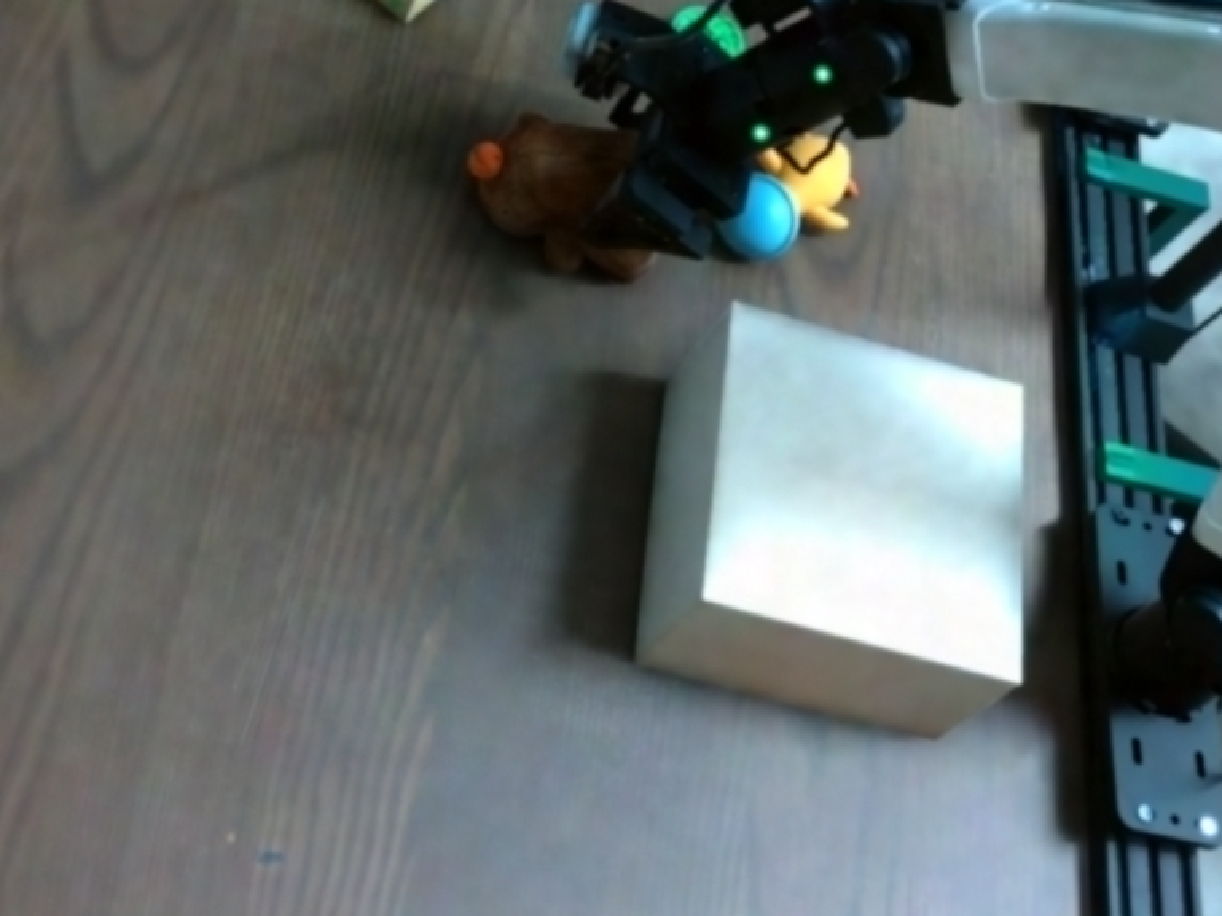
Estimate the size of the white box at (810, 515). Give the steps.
Real size ≈ 20.8 cm
Opposite edges: (655, 475), (1020, 570)
Apparent size = √((1020 − 655)² + (570 − 475)²) = 377 px
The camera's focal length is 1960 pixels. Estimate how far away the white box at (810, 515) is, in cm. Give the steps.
Depth = focal length × real size ÷ apparent size = 1960 × 20.8 ÷ 377 = 108.1 cm
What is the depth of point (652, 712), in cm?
107.0
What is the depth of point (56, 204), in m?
1.121
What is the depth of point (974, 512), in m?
1.077
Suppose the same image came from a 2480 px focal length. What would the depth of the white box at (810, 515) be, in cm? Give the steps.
Depth = focal length × real size ÷ apparent size = 2480 × 20.8 ÷ 377 = 136.8 cm
